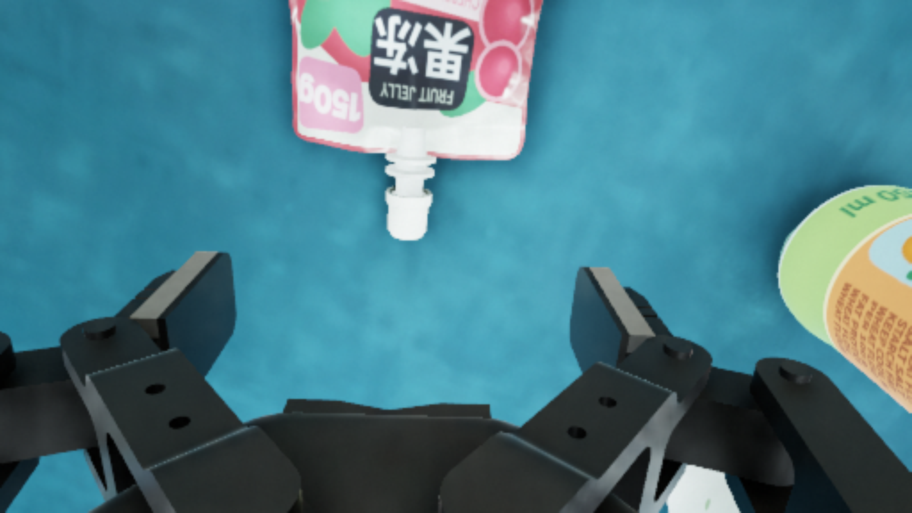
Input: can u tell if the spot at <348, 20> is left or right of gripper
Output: left
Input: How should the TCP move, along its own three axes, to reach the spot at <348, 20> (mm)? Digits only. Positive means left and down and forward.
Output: [19, -64, 61]
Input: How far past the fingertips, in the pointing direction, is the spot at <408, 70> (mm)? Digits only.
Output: 65
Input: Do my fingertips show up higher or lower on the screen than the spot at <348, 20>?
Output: lower
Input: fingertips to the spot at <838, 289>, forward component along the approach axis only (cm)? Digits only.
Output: 3.6
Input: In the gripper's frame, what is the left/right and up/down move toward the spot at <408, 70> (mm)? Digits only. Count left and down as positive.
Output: [1, -48]
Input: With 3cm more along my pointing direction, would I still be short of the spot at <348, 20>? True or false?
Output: true
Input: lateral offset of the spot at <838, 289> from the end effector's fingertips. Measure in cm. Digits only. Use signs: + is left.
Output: -14.2
